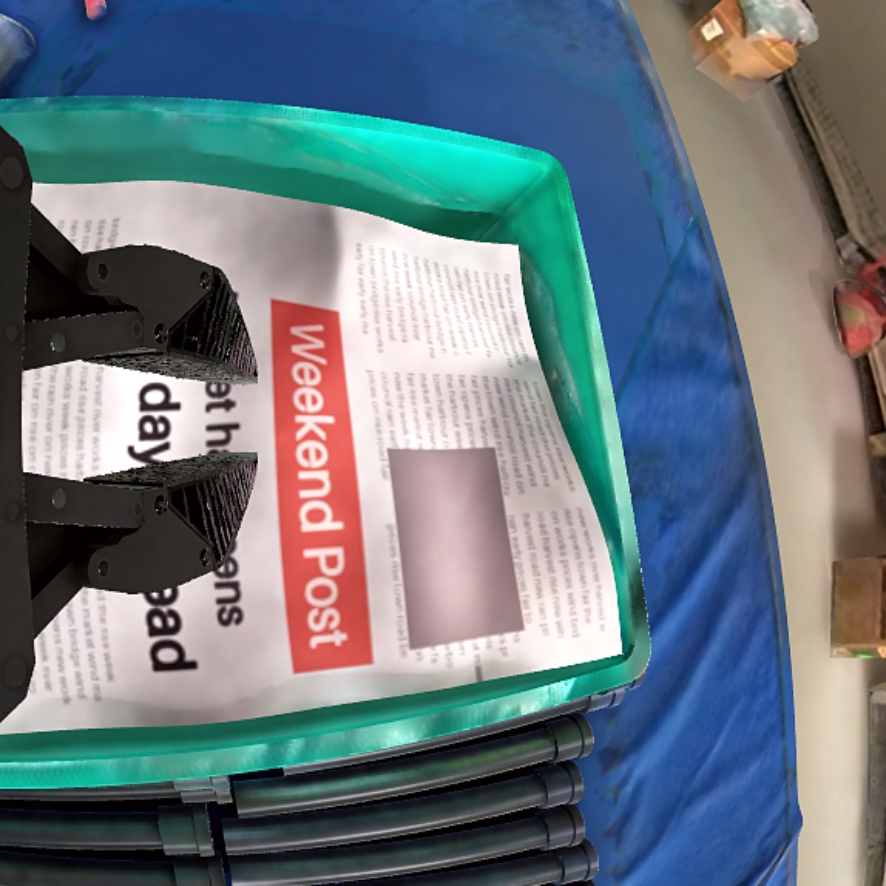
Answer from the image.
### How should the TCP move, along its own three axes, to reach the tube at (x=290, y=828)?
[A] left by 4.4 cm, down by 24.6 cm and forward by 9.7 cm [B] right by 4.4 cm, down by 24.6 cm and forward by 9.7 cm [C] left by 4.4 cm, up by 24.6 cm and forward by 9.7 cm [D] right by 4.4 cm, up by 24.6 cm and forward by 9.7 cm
[A] left by 4.4 cm, down by 24.6 cm and forward by 9.7 cm

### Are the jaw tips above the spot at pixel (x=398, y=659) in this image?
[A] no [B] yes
[B] yes

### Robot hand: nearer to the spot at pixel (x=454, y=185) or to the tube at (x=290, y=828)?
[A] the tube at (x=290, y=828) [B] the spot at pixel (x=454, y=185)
[B] the spot at pixel (x=454, y=185)

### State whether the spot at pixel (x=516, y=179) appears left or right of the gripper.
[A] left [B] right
[B] right

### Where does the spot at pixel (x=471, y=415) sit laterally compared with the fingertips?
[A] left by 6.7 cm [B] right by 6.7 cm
[B] right by 6.7 cm

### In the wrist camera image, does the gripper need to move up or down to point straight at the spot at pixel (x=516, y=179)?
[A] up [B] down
[A] up

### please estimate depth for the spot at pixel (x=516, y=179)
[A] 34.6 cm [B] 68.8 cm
[A] 34.6 cm

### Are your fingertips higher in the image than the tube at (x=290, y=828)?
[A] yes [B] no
[A] yes

